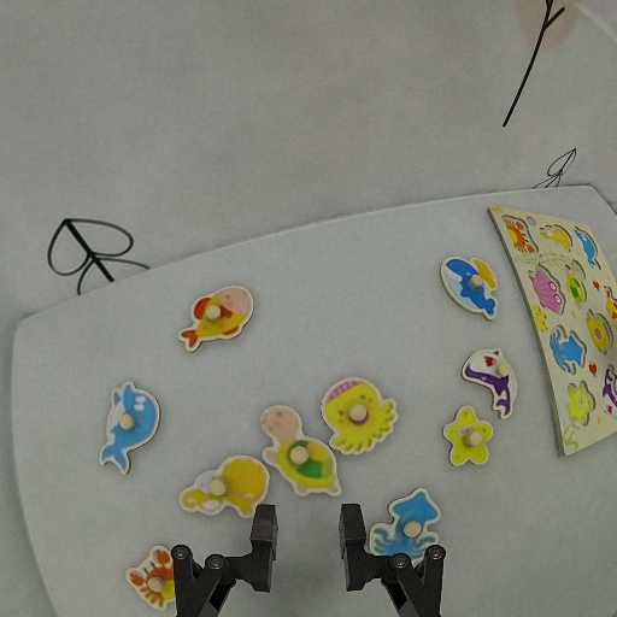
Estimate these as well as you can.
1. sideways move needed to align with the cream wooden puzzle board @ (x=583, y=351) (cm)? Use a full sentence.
The left/right gap between the gripper fingers and the cream wooden puzzle board @ (x=583, y=351) measures 30.4 centimeters right.
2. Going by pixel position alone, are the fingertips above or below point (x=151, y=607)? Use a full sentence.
The fingertips appear above point (x=151, y=607) in the picture.
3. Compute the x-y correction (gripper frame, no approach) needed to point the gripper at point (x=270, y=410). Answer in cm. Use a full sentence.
Aligning the claw with point (x=270, y=410) in the gripper frame takes 2.7 centimeters left and 2.4 centimeters down.
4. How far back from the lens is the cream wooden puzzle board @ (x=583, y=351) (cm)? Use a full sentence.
The distance between the lens and the cream wooden puzzle board @ (x=583, y=351) is 23.5 centimeters.
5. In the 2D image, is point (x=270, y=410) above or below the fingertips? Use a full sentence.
Point (x=270, y=410) appears above the fingertips in the 2D image.
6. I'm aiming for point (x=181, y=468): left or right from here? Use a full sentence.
To bring the tool in line with point (x=181, y=468), nudge it left.
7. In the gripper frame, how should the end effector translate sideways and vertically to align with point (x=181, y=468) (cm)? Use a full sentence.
The alignment correction needed for point (x=181, y=468) in the gripper's own frame is 9.4 centimeters left and 6.1 centimeters down.
